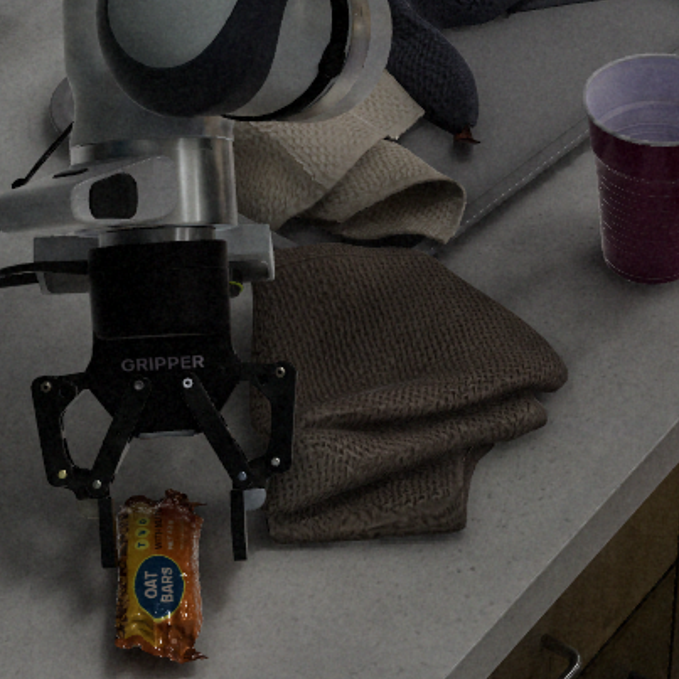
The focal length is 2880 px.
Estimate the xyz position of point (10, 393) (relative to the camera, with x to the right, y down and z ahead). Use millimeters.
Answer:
(-193, 32, 1684)

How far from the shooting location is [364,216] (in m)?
1.790

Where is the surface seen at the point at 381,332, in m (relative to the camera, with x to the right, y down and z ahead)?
(0.024, -0.004, 1.668)

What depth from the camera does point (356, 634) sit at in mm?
1531

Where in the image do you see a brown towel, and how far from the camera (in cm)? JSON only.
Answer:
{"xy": [423, 405], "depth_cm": 161.3}

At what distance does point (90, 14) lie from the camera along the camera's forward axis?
1.505 metres

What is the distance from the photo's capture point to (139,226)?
58.84 inches

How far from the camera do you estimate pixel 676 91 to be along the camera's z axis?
1736 millimetres

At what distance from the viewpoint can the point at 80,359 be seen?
170.6 centimetres

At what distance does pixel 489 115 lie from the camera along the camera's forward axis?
6.168 ft

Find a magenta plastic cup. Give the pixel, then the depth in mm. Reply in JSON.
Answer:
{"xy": [668, 189], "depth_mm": 1690}

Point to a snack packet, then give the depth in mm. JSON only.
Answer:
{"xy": [160, 561], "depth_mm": 1537}

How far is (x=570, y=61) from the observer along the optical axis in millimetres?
1925

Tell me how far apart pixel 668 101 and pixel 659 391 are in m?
0.187

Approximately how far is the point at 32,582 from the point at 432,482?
225mm
